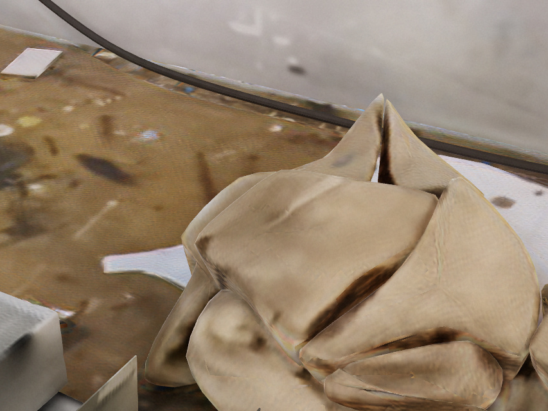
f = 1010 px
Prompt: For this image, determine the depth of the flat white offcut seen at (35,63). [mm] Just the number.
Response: 810

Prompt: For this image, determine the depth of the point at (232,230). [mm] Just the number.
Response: 436

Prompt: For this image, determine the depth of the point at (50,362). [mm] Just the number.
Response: 392

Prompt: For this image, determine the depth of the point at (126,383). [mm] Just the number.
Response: 369

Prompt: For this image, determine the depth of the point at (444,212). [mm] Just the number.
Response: 429

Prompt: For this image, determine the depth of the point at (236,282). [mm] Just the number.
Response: 431

